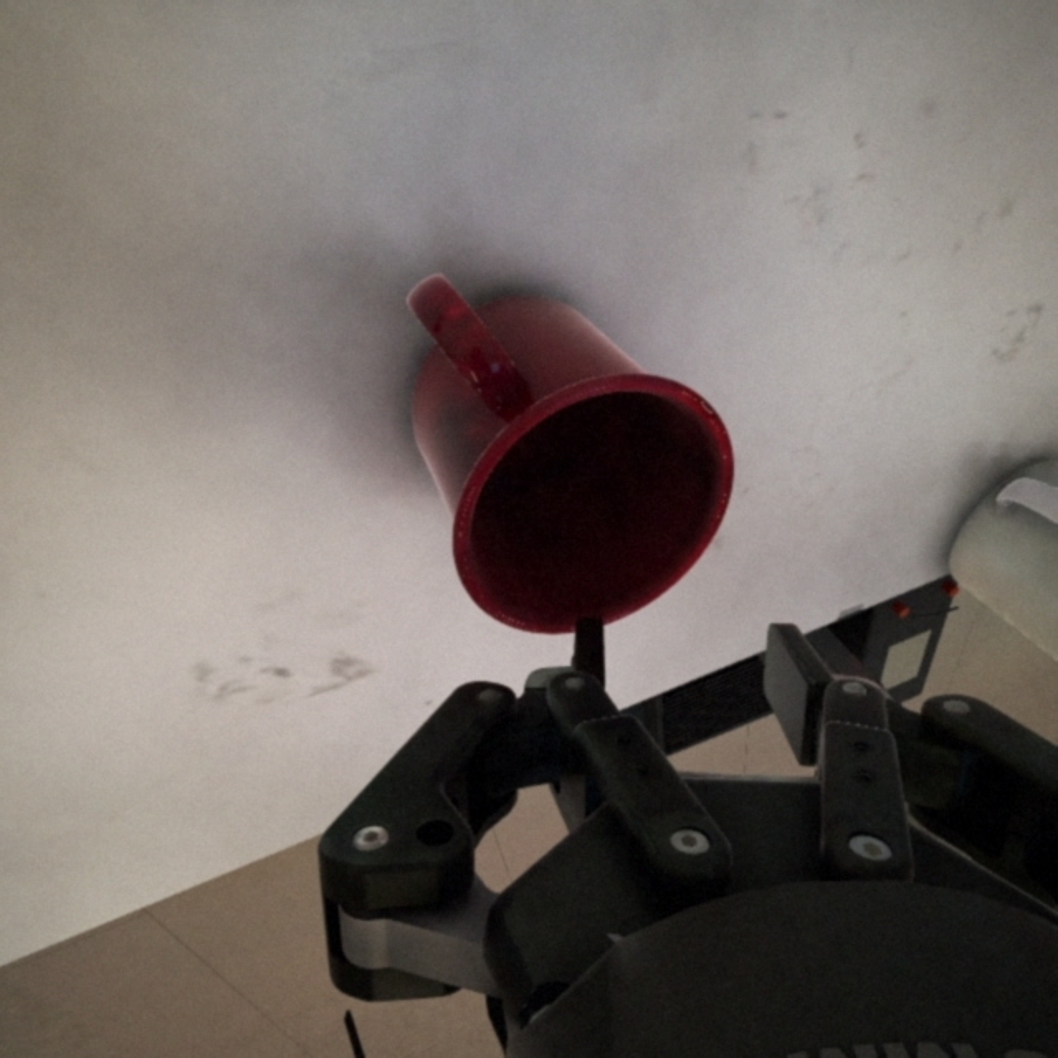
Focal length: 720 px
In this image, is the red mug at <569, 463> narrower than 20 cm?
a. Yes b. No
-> a. Yes
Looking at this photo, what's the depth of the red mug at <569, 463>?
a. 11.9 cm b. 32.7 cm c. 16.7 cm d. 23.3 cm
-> b. 32.7 cm
